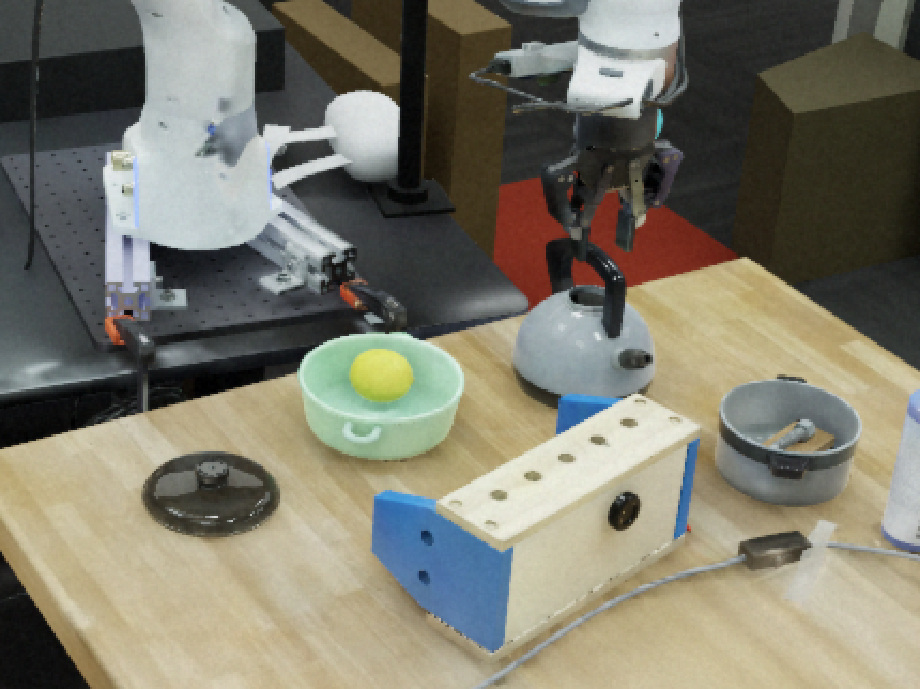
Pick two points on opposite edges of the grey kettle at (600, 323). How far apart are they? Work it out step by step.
Real size ≈ 11.8 cm
Opposite edges: (522, 323), (646, 323)
Apparent size = 646 - 522 = 124 px
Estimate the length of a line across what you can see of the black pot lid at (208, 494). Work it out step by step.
Real size ≈ 12.3 cm
Opposite edges: (141, 494), (279, 494)
Apparent size = 279 - 141 = 138 px
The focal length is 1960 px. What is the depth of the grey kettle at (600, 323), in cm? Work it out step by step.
Distance from the camera = focal length · real size / apparent size = 1960 · 11.8 / 124 = 186.5 cm
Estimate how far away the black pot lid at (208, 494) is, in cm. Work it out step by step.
Distance from the camera = focal length · real size / apparent size = 1960 · 12.3 / 138 = 174.7 cm
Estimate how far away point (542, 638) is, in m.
1.591
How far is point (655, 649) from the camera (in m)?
1.580
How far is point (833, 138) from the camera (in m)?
3.521
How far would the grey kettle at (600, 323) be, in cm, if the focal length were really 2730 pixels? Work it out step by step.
Distance from the camera = focal length · real size / apparent size = 2730 · 11.8 / 124 = 259.8 cm
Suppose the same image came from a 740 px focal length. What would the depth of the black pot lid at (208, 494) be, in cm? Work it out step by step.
Distance from the camera = focal length · real size / apparent size = 740 · 12.3 / 138 = 66.0 cm
